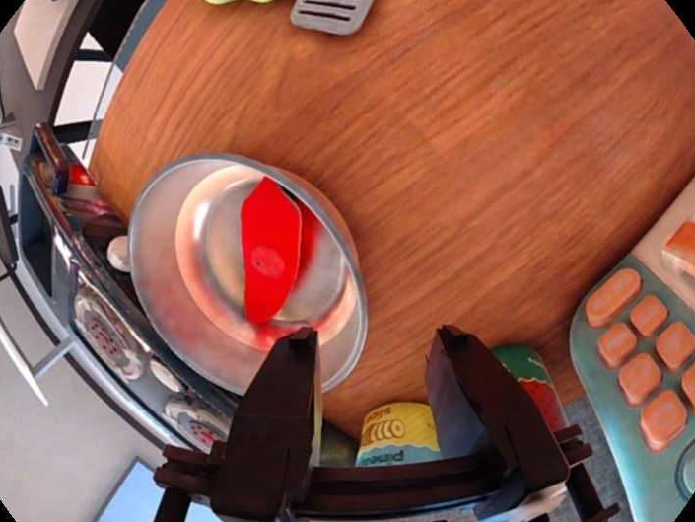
Question: Along the viewing direction, how far away is the flat red pointed slab at 262,225 in centimeters? Just the number.
Answer: 12.5

Question: Checking: how far is the surface at 425,136 from my camera right now in centimeters? Just the number.
Answer: 11.3

Question: how far away is the surface at 565,207 from the camera in this shot
(in centimeters) Just the number.
Answer: 11.1

Question: From the viewpoint of this shot, is the surface at 150,310 under 25 centimetres away?
Answer: yes

